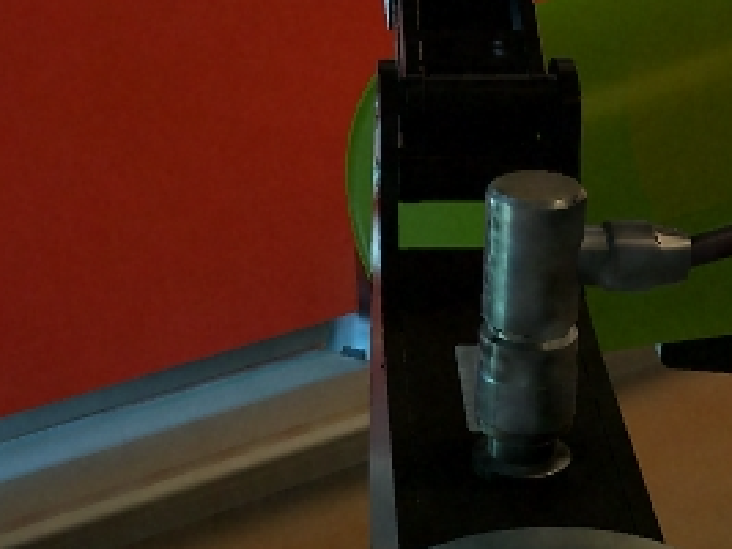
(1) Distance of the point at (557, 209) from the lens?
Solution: Around 153 mm
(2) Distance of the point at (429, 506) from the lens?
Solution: Around 160 mm
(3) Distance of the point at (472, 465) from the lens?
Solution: Around 167 mm
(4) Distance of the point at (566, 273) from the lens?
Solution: Around 156 mm
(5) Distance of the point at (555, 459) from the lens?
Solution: Around 166 mm
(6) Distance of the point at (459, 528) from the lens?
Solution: Around 157 mm
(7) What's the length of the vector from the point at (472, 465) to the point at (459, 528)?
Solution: Around 12 mm
